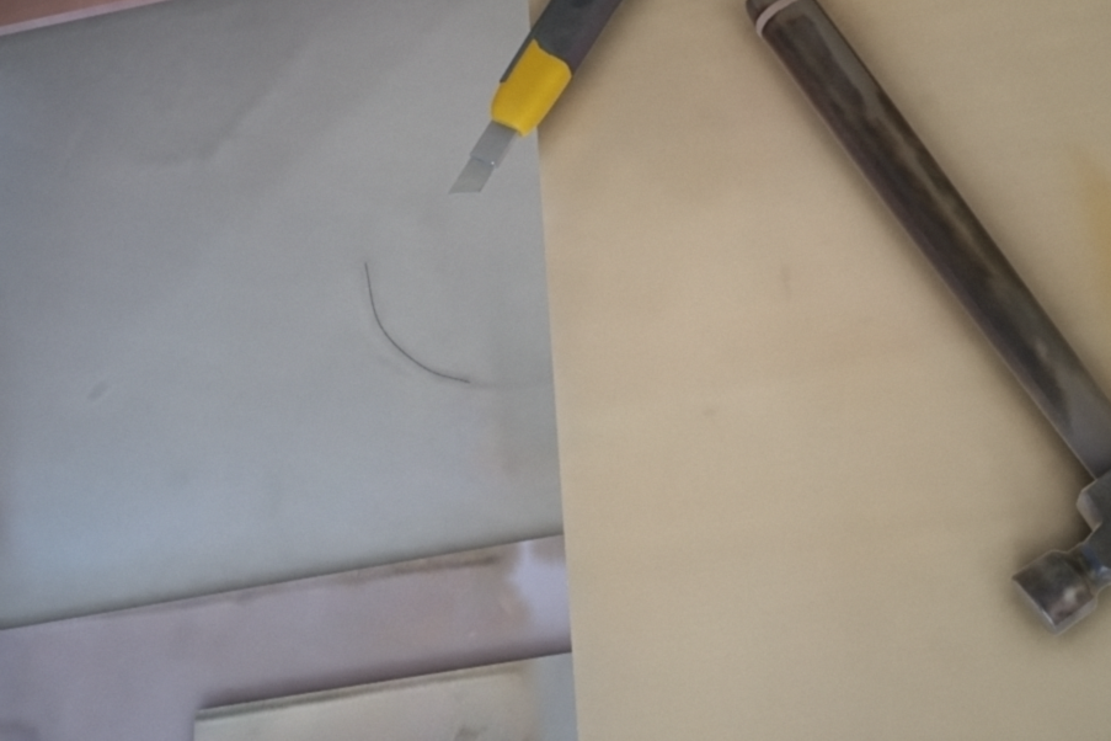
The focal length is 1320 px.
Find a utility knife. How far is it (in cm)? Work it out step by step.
Pixel: (561, 53)
Edge pixels: (525, 39), (575, 73)
Span in the image = √((575 − 525)² + (73 − 39)²) = 60 px
Actual span ≈ 3.0 cm
Depth = focal length × actual span / span in the image = 1320 × 3.0 / 60 = 66.0 cm
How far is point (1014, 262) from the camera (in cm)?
57.0
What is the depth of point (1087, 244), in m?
0.566
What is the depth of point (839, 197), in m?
0.602
